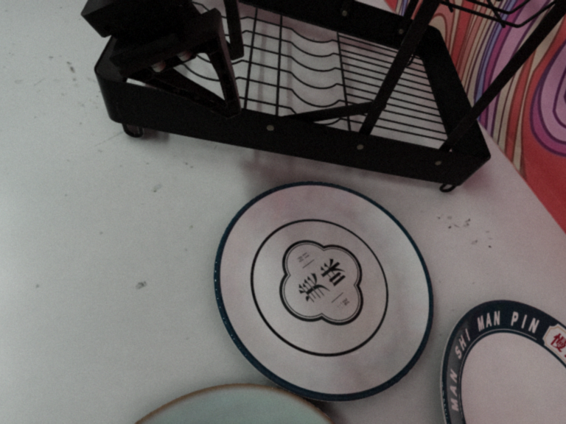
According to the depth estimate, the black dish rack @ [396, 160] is 359 mm from the camera.
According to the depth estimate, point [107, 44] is 319 mm from the camera.
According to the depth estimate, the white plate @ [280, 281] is 298 mm from the camera.
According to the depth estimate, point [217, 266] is 274 mm from the camera.
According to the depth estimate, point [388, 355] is 270 mm from the camera.
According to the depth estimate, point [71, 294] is 269 mm from the camera.
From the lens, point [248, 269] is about 294 mm away.
